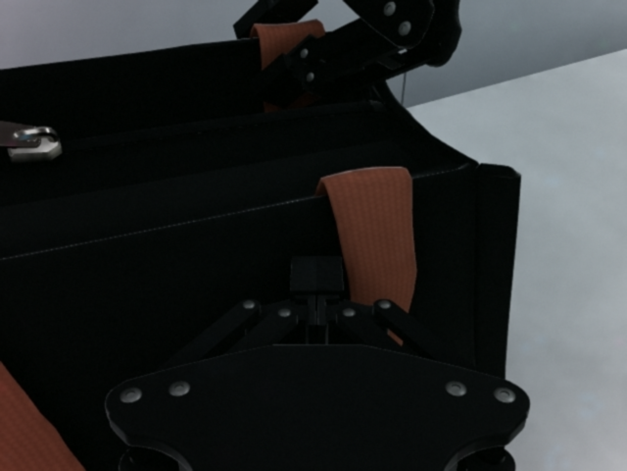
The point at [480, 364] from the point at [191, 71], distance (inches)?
6.5
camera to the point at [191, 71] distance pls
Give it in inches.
9.6
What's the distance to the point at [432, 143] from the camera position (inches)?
8.3
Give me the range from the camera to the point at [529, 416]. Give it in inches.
12.0
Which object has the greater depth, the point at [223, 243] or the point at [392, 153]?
point at [392, 153]
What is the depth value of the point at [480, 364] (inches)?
9.8
